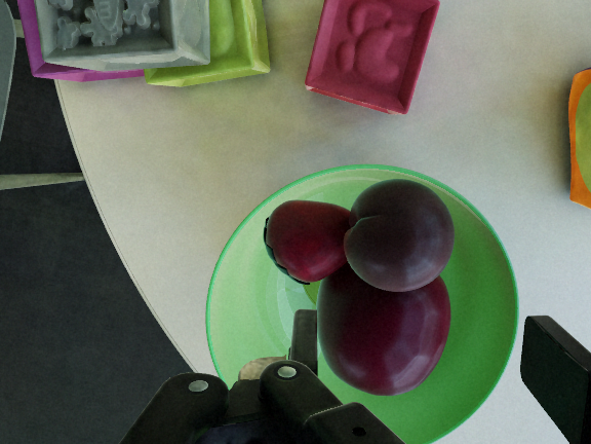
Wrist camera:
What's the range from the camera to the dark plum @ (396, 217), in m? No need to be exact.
around 0.22 m
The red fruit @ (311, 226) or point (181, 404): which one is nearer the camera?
point (181, 404)
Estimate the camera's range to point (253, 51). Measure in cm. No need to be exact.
around 29 cm
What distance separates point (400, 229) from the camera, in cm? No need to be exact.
around 22 cm
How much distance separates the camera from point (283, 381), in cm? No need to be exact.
around 11 cm
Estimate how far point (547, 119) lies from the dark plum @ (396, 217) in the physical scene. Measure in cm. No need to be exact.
around 15 cm
